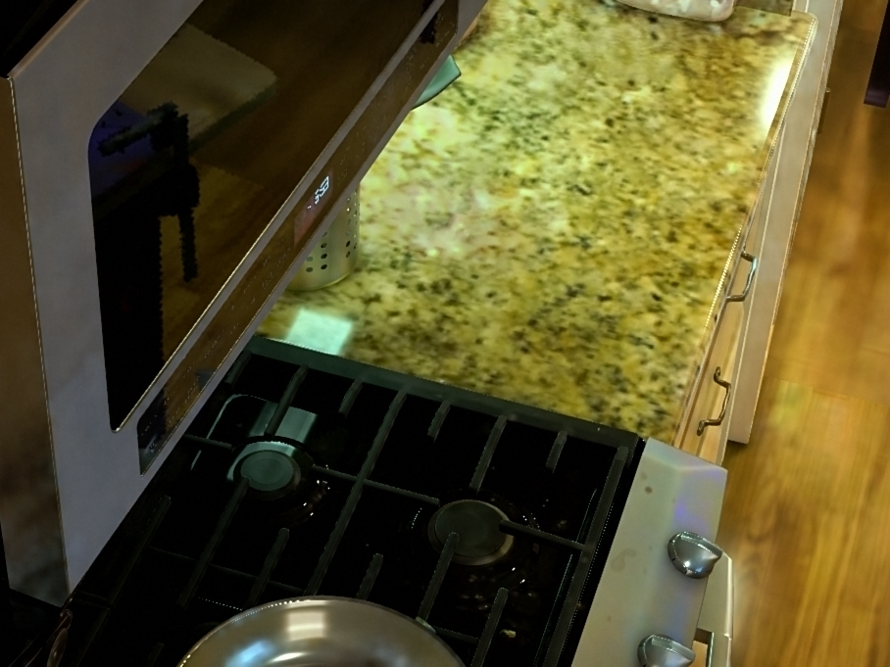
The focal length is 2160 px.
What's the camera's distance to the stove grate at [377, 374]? ~2.14 m
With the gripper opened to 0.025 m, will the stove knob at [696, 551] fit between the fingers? no
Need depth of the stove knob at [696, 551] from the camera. ~1.98 m
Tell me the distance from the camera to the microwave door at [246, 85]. ~1.27 m
